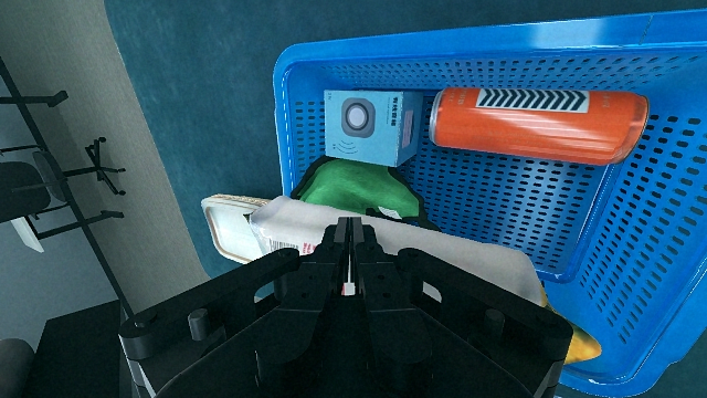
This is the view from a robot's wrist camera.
[request] Is it pixel (452, 394) or the orange drink can at (471, 124) that's farther from the camera?
[reply] the orange drink can at (471, 124)
[request] Is it the light blue speaker box at (375, 121) or pixel (140, 39) that's farther from the camera?
[reply] pixel (140, 39)
[request] Is it pixel (329, 264) or the blue basket at (678, 312) that's farther from the camera?
[reply] the blue basket at (678, 312)
[request] Is it pixel (104, 373) or pixel (551, 64) that's farther from the camera?
[reply] pixel (551, 64)
[request] Is it pixel (345, 278) or pixel (549, 196) that's farther from the camera?
[reply] pixel (549, 196)
[request] Please compute the straight-line distance between the orange drink can at (471, 124) and the blue basket at (678, 312).
[reply] approximately 19 centimetres
[request] Any idea how far the light blue speaker box at (375, 121) is from pixel (329, 264)?
[reply] approximately 19 centimetres
[request] So how far is pixel (549, 196) from pixel (140, 39)?
[reply] approximately 75 centimetres
